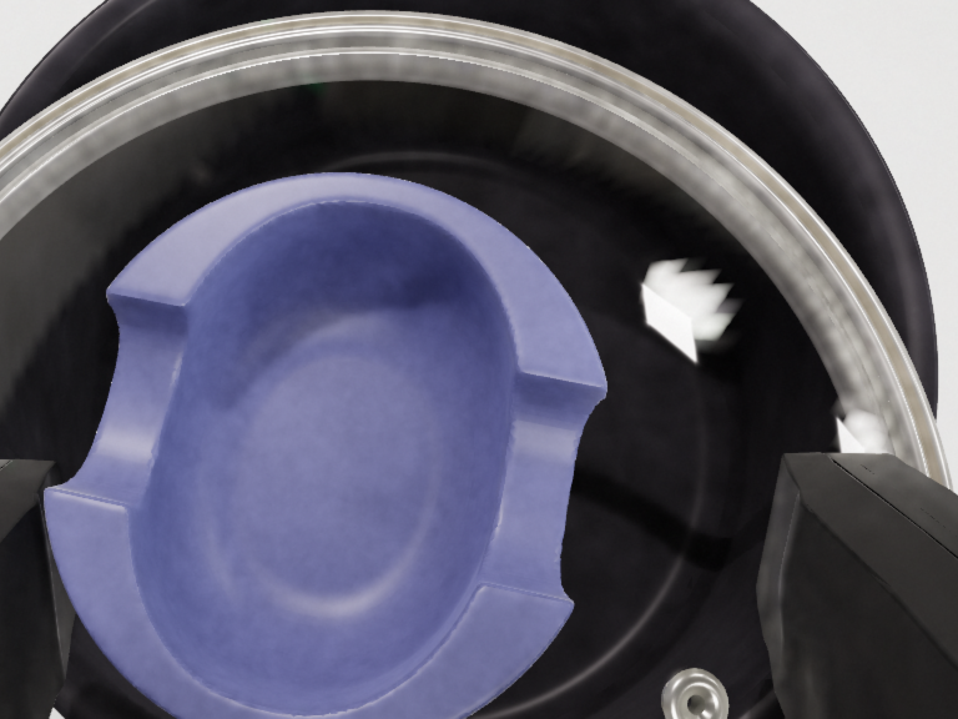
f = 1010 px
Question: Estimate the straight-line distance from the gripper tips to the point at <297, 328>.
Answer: approximately 28 millimetres

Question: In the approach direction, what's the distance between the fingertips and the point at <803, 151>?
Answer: approximately 77 millimetres

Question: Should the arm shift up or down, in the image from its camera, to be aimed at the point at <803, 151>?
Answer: up

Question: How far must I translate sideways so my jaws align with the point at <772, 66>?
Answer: right by 64 millimetres

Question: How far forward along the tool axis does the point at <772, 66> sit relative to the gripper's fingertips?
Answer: approximately 82 millimetres

